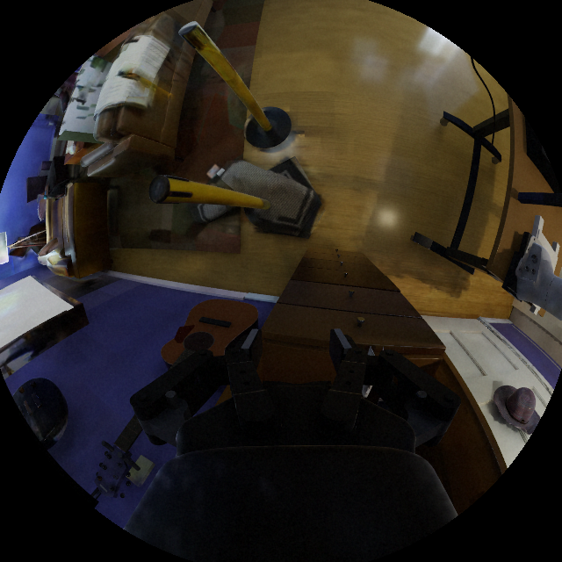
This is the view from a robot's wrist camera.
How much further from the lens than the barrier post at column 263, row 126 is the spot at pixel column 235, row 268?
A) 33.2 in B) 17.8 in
B
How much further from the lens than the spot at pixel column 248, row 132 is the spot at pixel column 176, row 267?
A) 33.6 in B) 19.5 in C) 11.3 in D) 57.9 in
B
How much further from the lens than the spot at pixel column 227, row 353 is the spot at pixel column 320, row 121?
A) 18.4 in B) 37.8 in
B
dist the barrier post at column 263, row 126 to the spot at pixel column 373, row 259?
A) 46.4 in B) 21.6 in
A
